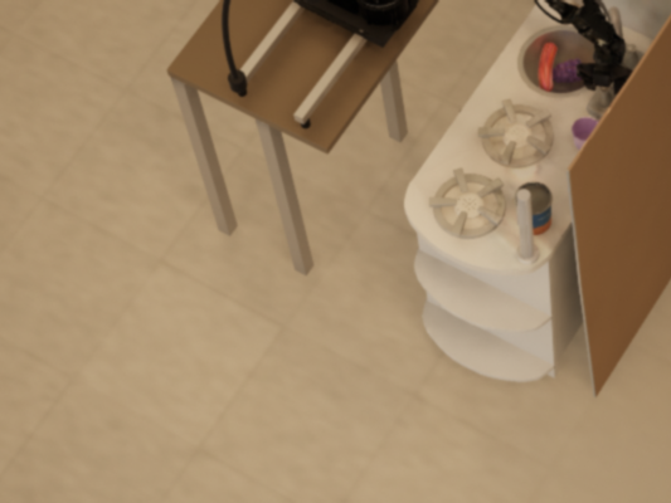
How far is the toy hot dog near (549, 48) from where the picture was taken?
4.16 m
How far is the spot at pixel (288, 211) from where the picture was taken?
4.32 m
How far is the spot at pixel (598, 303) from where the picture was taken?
4.11 m
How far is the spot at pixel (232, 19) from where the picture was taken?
4.14 m
